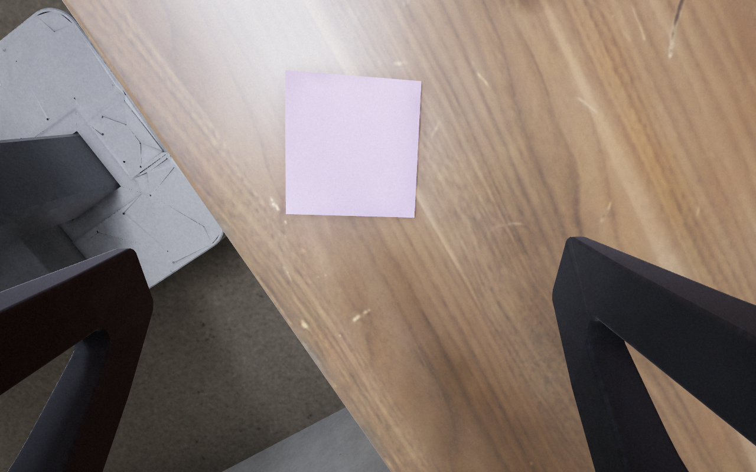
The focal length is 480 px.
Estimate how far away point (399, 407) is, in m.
0.314
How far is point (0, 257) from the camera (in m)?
0.789
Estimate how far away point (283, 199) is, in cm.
27.8
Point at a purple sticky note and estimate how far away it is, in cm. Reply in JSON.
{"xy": [354, 130], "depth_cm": 26.5}
